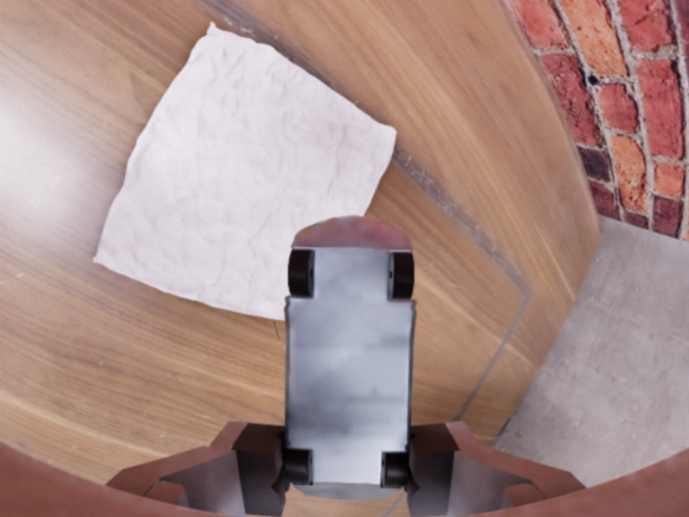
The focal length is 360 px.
Prompt: Not the pixel distance, the real one: how far is the white tissue at <239, 153> from the point at <112, 304>, in centimetres?
Response: about 14.9 cm

Prompt: How far are the point at <519, 275> and the point at <486, 193> from each other, in centimetres?
Response: about 16.9 cm

Prompt: What's the depth of the point at <519, 275> in this frame, in centimetres?
Response: about 50.8 cm

